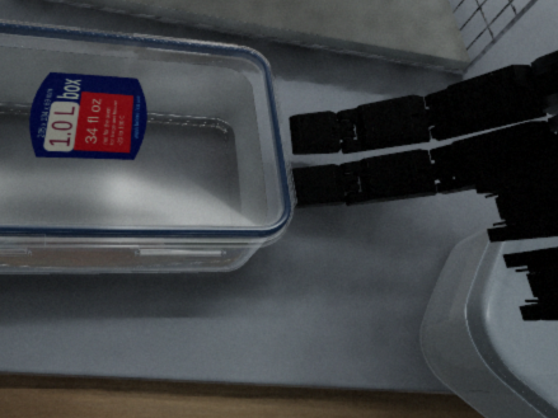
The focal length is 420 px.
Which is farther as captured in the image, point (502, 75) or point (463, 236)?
point (463, 236)

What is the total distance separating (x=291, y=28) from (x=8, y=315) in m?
0.286

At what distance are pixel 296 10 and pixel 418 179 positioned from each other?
0.197m

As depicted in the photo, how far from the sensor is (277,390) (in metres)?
0.253

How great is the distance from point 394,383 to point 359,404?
25mm

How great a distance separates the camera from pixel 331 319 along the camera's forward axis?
0.262m

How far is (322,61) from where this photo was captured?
35.5 cm

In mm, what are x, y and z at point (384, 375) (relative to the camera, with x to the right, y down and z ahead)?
(56, 90, 258)

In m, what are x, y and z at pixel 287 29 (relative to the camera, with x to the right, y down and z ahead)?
(0.007, -0.150, 0.338)

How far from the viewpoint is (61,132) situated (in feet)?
0.591

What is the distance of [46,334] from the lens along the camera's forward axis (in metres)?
0.209

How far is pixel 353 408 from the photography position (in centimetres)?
26.3

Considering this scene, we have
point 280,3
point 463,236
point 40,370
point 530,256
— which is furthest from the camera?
point 280,3

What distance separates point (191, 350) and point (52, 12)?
26.6cm

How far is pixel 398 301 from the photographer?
0.921 ft

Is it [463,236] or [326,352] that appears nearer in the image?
[326,352]

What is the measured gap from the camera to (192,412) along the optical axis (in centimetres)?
23.4
